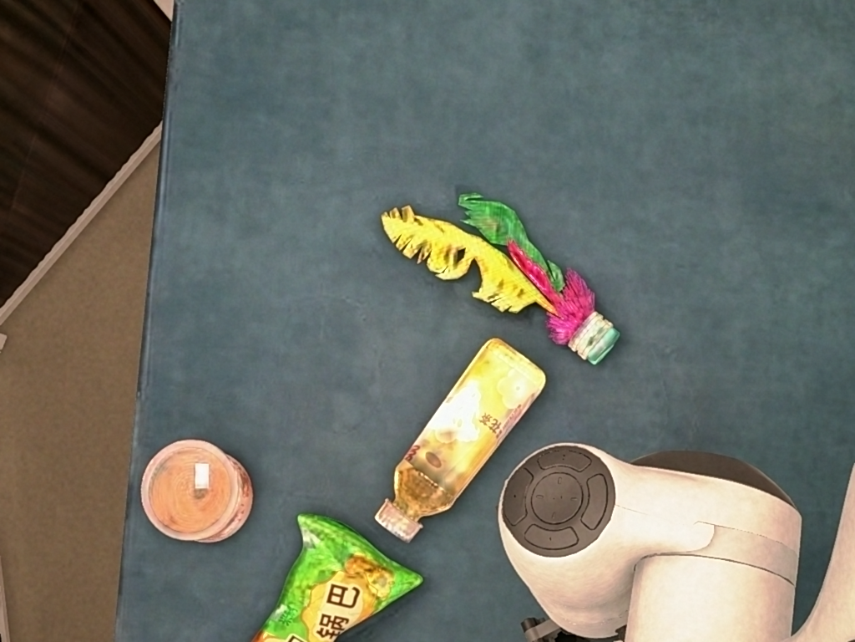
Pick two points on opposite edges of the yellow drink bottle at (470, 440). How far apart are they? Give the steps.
Real span ≈ 6.1 cm
Edges: (435, 413), (490, 455)
Span in the image = √((490 − 435)² + (455 − 413)²) = 69 px
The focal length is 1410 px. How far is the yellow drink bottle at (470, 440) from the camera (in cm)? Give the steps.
Depth = focal length × real span ÷ span in the image = 1410 × 6.1 ÷ 69 = 124.7 cm
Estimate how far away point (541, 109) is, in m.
1.302
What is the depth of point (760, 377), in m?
1.240
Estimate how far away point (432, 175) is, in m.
1.305
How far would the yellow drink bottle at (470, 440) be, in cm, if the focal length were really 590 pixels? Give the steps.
Depth = focal length × real span ÷ span in the image = 590 × 6.1 ÷ 69 = 52.2 cm
